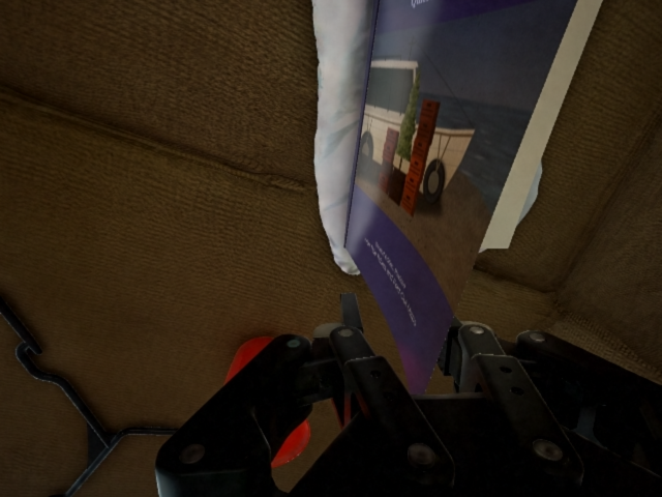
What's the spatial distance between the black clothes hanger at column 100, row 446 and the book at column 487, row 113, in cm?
~44.6 cm
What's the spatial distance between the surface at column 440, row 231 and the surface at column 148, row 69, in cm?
~21.8 cm
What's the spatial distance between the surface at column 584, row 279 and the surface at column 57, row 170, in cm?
~45.8 cm
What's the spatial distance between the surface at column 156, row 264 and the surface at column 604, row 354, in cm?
~39.7 cm
